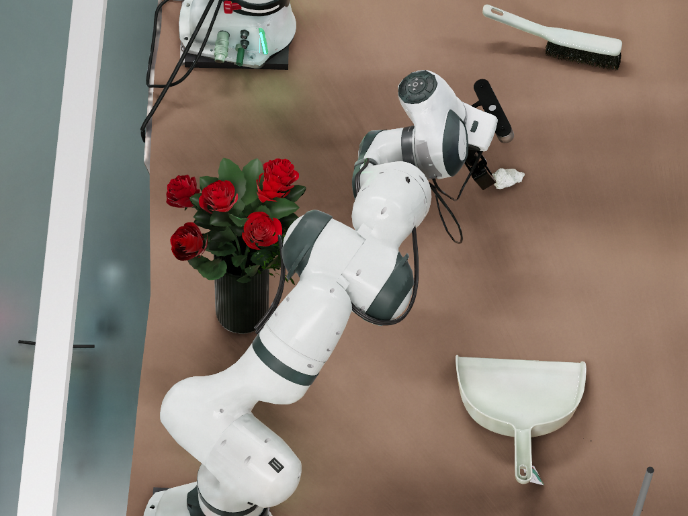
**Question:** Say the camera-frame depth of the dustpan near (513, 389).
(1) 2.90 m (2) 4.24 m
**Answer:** (2)

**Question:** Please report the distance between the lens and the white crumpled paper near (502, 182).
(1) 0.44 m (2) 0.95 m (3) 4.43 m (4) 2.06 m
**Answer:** (3)

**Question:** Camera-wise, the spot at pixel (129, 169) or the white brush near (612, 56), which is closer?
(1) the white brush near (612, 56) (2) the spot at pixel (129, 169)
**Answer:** (1)

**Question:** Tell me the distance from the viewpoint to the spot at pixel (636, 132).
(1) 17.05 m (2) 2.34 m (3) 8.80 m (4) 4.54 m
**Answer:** (4)

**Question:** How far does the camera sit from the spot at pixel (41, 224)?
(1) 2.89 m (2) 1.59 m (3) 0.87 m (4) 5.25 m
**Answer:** (4)

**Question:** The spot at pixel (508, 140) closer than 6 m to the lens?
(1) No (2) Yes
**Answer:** (2)

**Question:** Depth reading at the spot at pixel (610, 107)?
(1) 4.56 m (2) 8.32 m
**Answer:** (1)

